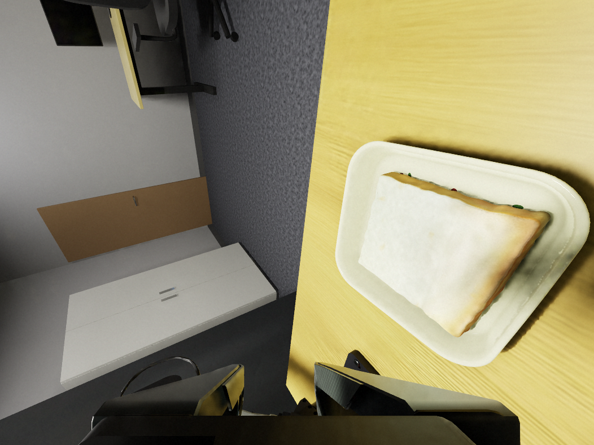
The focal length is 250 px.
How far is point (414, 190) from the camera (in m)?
0.19
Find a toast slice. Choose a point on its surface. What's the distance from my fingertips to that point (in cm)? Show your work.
Where the fingertips would meet: at (279, 380), depth: about 12.1 cm
Toast slice: at (456, 259), depth: about 17.6 cm
Forward = object depth - fingertip depth = 17.6 - 12.1 = 5.5 cm
Right of the fingertips: about 12.8 cm
Down from the fingertips: about -5.3 cm
Distance = sqrt(forward^2 + right^2 + down^2) = sqrt(5.5^2 + 12.8^2 + (-5.3)^2) = 14.9 cm
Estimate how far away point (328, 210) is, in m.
0.31
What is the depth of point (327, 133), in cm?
27.9
